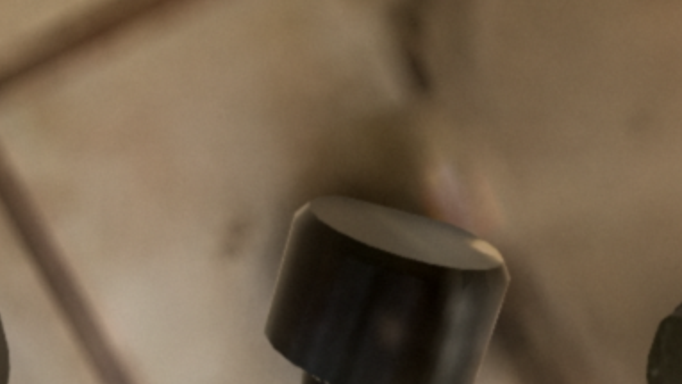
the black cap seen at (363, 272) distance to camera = 139 mm
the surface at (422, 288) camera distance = 138 mm
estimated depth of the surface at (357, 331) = 140 mm
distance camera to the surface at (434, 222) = 162 mm
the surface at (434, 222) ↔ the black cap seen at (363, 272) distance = 26 mm
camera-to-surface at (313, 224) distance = 145 mm
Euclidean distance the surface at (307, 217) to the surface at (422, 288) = 20 mm
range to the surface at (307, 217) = 148 mm
